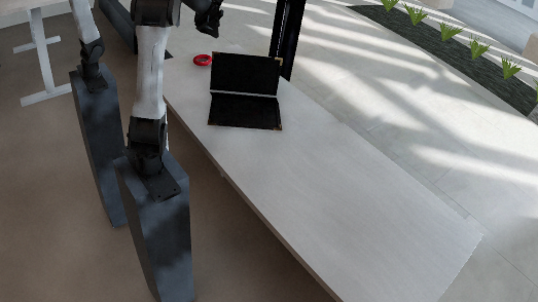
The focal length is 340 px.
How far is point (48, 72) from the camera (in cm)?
204.5
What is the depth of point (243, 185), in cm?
81.2
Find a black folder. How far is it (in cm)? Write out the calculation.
Position in the image: (236, 67)
Endpoints: (211, 70), (279, 76)
Apparent span = √((279 − 211)² + (76 − 70)²) = 68 px
Real span ≈ 22.2 cm
Depth = focal length × real span / apparent span = 340 × 22.2 / 68 = 111.0 cm
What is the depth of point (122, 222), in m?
1.442
